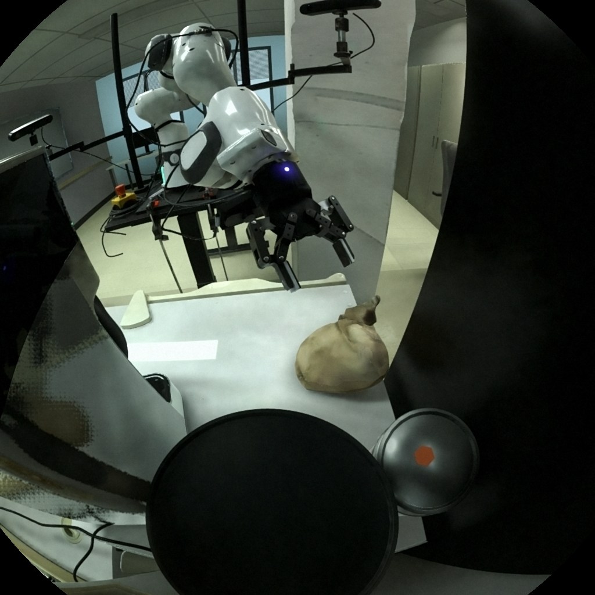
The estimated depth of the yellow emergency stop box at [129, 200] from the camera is 31.3 inches.
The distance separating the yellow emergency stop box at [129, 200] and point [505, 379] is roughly 43.7 inches.
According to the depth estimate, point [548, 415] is 3.7 inches from the camera.
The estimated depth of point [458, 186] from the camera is 6.8 inches.
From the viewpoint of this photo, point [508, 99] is 3.6 inches away.
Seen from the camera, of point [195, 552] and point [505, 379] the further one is point [505, 379].
